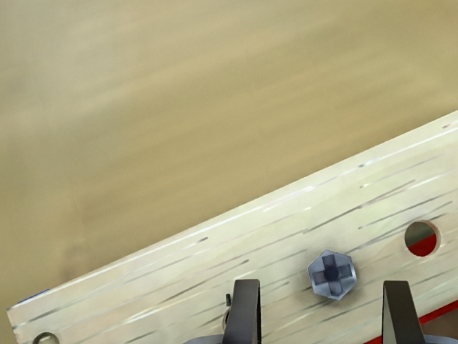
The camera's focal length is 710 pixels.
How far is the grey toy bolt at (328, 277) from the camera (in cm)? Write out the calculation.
True span ≈ 2.0 cm
Edges: (314, 292), (350, 256)
Span in the image = sqrt((350 - 314)^2 + (292 - 256)^2) = 51 px
Depth = focal length * true span / span in the image = 710 * 2.0 / 51 = 27.8 cm
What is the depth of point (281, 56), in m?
0.426
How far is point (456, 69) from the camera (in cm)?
42.6
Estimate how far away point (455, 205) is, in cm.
29.1
